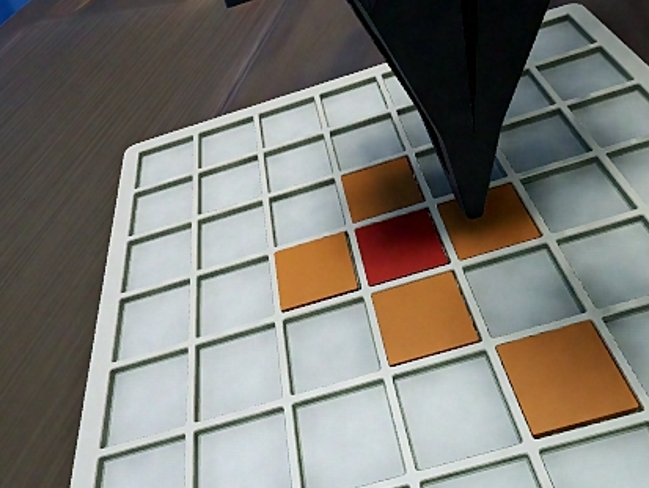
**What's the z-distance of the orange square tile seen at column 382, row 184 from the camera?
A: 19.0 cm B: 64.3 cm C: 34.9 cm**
A

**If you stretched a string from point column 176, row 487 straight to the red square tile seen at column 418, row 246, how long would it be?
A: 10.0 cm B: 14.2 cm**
A

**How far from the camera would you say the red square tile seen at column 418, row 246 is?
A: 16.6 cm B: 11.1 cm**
A

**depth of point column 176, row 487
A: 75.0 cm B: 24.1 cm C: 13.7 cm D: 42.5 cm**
C

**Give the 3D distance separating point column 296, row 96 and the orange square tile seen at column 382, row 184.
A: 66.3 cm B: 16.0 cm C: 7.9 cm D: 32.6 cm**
C

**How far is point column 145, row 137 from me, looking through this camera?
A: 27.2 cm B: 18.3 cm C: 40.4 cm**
A

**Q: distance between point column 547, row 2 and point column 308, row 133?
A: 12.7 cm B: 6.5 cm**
A

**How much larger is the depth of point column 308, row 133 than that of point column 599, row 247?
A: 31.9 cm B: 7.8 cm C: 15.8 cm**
B

